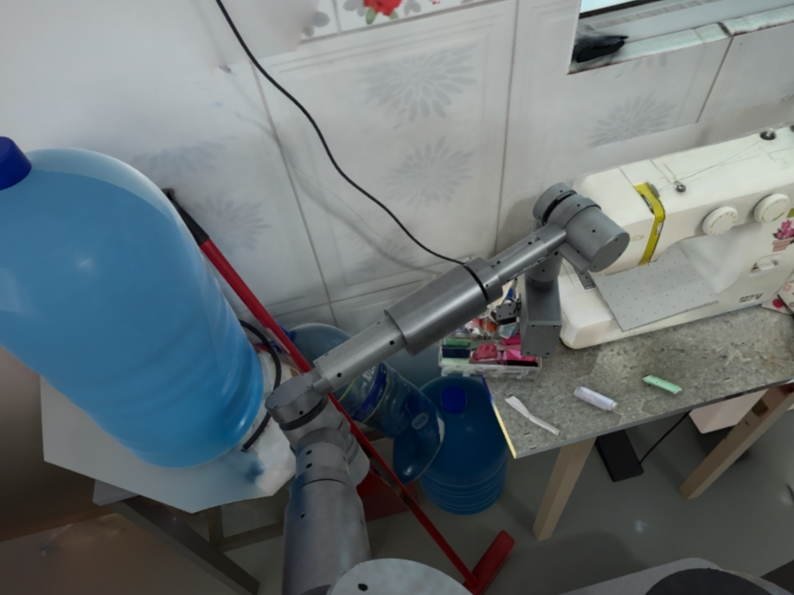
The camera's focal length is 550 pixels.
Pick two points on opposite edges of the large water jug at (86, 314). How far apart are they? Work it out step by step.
True span ≈ 24.7 cm
Opposite edges: (38, 373), (174, 208)
Span in the image = √((174 − 38)² + (373 − 208)²) = 214 px
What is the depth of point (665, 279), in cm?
90.9
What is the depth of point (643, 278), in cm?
91.7
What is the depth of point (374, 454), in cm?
107.4
